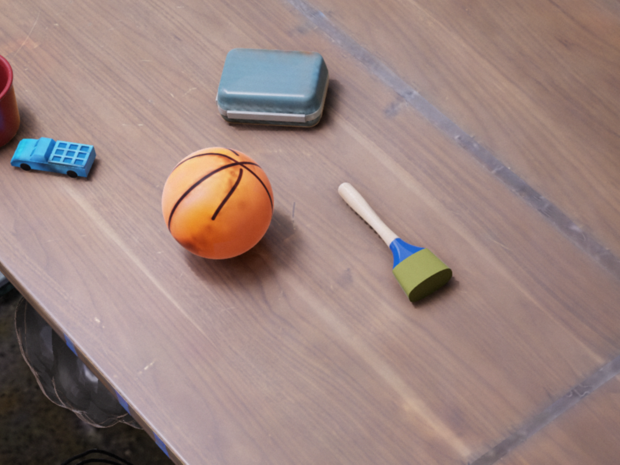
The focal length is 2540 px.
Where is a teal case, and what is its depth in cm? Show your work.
Location: (295, 84)
Endpoints: (219, 84), (327, 90)
Apparent size = √((327 − 219)² + (90 − 84)²) = 108 px
Physical size ≈ 11.9 cm
Distance from the camera = focal length × physical size ÷ apparent size = 2540 × 11.9 ÷ 108 = 279.9 cm
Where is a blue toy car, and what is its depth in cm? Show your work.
Location: (66, 155)
Endpoints: (15, 150), (93, 162)
Apparent size = √((93 − 15)² + (162 − 150)²) = 79 px
Physical size ≈ 8.9 cm
Distance from the camera = focal length × physical size ÷ apparent size = 2540 × 8.9 ÷ 79 = 286.2 cm
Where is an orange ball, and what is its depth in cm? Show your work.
Location: (221, 205)
Endpoints: (217, 146), (217, 259)
Apparent size = 259 − 146 = 113 px
Physical size ≈ 11.7 cm
Distance from the camera = focal length × physical size ÷ apparent size = 2540 × 11.7 ÷ 113 = 263.0 cm
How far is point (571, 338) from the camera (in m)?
2.563
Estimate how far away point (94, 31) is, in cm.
292.3
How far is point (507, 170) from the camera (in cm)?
271.3
